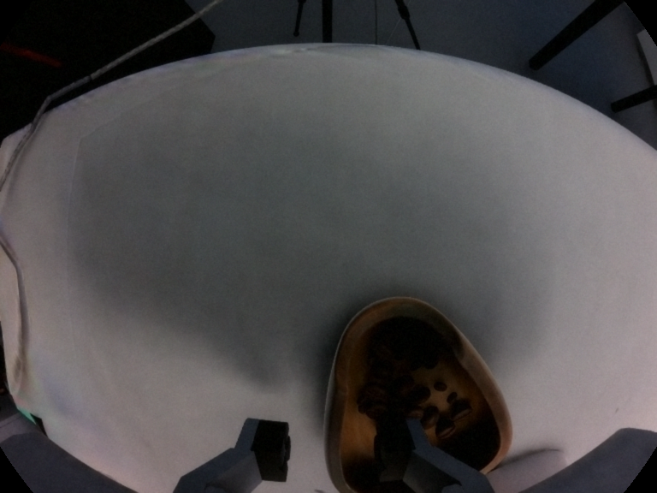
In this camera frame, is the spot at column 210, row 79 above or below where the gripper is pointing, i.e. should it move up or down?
up
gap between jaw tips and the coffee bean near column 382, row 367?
3.1cm
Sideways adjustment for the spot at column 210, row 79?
5.1cm to the left
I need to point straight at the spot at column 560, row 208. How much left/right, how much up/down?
9.5cm to the right / 8.3cm up
